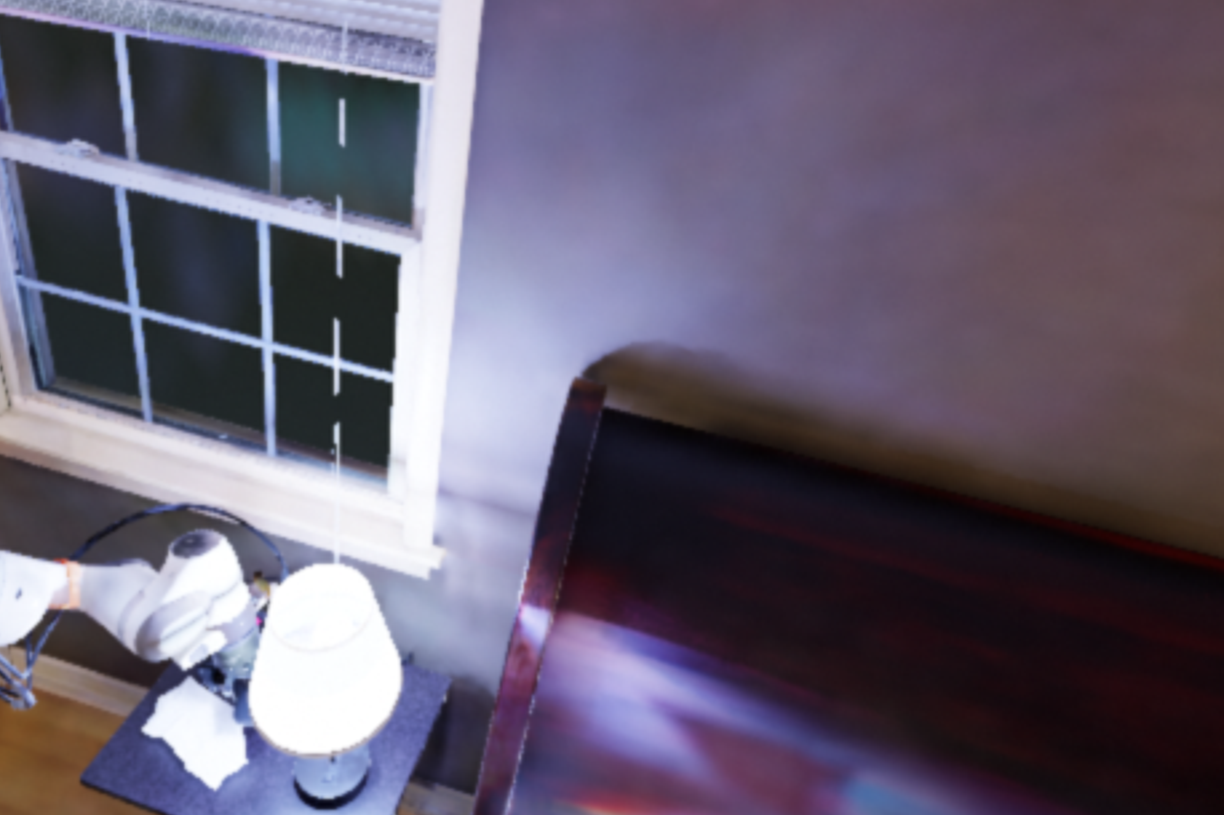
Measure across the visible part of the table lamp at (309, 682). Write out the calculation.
True size ≈ 21.0 cm
Opposite edges: (254, 668), (397, 705)
Apparent size = sqrt((397 - 254)^2 + (705 - 668)^2) = 148 px
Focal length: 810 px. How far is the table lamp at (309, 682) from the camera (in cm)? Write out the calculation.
Depth = focal length * true size / apparent size = 810 * 21.0 / 148 = 114.9 cm
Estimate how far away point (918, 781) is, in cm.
116.3
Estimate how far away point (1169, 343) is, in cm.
104.9
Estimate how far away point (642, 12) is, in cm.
101.2
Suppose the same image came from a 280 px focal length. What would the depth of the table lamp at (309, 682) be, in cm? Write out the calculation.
Depth = focal length * true size / apparent size = 280 * 21.0 / 148 = 39.7 cm
